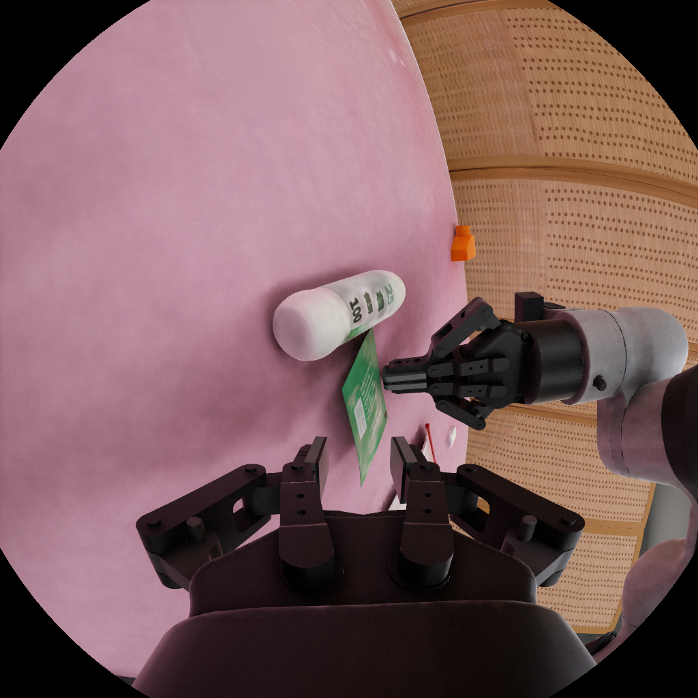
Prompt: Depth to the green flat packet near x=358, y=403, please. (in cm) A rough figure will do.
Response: 18 cm

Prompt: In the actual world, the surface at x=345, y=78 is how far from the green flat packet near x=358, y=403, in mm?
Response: 267 mm

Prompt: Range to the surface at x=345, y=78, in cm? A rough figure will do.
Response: 15 cm

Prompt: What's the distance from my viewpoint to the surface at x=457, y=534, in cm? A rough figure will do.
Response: 6 cm

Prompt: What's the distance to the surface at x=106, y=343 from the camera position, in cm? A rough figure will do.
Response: 8 cm

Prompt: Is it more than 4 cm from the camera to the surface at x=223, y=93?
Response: yes

